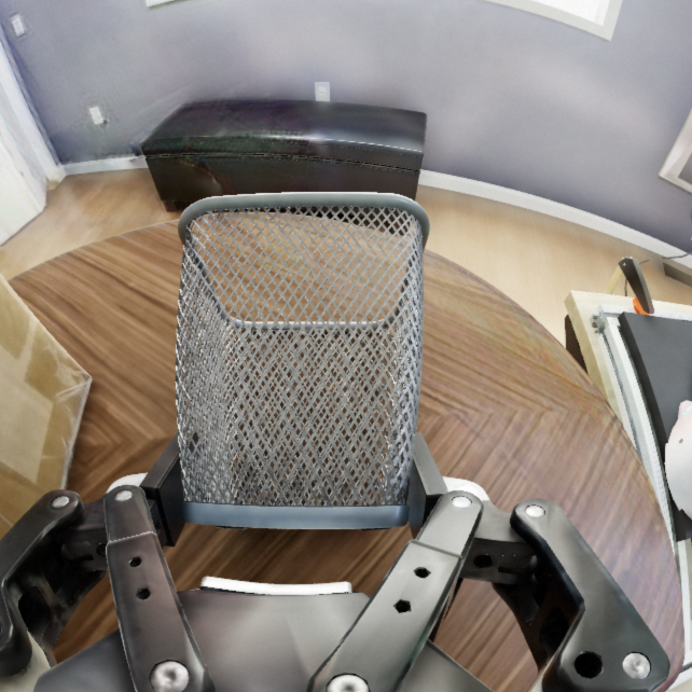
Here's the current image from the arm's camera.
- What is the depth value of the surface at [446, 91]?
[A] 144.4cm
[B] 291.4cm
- [A]
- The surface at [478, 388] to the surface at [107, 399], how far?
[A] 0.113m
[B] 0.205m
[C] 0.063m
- [B]
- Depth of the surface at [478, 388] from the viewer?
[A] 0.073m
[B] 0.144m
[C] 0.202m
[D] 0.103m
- [C]
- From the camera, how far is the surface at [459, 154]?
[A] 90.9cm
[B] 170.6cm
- [B]
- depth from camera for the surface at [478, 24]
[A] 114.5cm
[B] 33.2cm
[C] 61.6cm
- [A]
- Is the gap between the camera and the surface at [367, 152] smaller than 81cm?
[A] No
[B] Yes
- [A]
